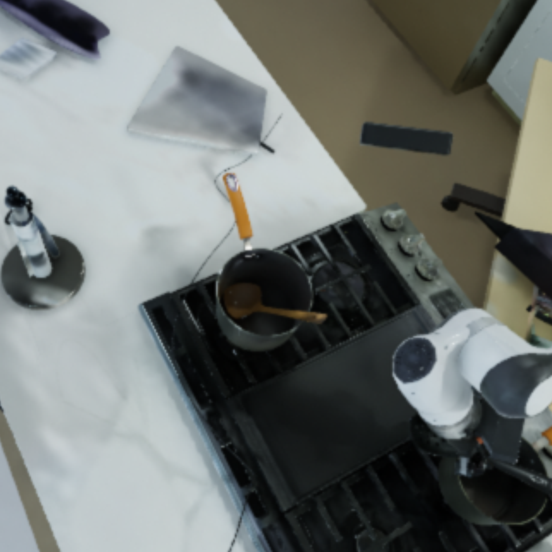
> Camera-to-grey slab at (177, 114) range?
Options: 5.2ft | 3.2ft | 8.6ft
5.2ft
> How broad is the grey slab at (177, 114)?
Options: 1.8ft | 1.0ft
1.0ft
